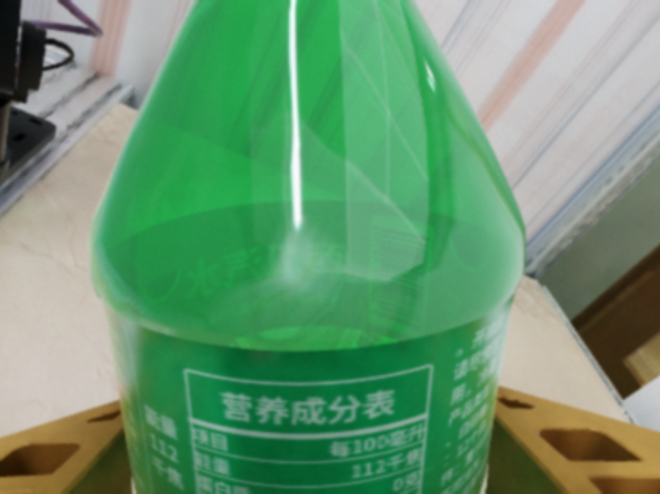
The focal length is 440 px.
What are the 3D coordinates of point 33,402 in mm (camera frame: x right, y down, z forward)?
(-169, 89, 243)

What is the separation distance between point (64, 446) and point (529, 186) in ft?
2.55

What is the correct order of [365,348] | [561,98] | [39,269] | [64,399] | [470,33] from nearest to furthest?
[365,348] → [64,399] → [39,269] → [470,33] → [561,98]

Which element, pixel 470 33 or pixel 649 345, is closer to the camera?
pixel 470 33

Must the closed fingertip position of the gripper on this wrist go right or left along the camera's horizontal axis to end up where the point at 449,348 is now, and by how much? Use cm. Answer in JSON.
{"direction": "right", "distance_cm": 1.7}

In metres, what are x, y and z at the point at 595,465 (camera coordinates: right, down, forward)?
(0.036, 0.029, 0.059)

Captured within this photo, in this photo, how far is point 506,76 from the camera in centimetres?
63.0

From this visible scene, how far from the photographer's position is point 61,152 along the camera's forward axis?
0.42 m

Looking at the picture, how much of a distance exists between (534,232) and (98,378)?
740mm

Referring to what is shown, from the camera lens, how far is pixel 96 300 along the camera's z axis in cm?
31.4

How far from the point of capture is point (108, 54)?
0.58 m

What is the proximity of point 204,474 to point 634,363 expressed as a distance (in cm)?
81.0

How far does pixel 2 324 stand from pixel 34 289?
0.04 m

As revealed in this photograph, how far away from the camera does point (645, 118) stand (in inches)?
26.68

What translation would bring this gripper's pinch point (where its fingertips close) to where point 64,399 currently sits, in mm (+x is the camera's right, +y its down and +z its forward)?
(-153, 56, 158)

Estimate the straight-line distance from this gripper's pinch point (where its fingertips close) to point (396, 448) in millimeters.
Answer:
50

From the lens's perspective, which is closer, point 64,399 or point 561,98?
point 64,399

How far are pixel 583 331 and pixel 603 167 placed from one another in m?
1.29

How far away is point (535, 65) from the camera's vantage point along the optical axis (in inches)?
24.56

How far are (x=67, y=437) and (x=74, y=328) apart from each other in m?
0.26

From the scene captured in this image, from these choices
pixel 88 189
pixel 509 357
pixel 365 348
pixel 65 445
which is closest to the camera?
pixel 365 348

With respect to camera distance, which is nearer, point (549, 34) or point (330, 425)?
point (330, 425)

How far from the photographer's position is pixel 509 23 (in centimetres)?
59.0

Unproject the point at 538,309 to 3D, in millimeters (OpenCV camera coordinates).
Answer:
(320, 96, 678)

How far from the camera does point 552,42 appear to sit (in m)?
0.61

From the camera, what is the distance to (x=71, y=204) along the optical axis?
374 millimetres

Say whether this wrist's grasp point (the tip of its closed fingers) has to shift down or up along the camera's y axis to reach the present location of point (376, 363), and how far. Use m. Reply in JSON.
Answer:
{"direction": "up", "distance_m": 0.023}
